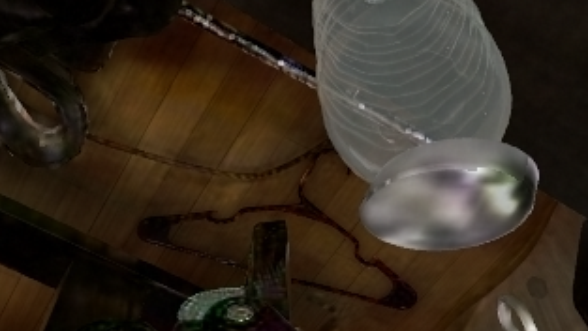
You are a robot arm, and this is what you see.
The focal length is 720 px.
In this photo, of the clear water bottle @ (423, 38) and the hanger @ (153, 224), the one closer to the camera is the clear water bottle.
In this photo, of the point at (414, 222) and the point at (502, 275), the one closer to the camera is the point at (414, 222).
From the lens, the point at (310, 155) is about 934 mm away.
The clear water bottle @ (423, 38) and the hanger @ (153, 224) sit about 841 mm from each other.
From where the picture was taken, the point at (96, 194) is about 979 mm away.
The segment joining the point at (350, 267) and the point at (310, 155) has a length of 208 mm.
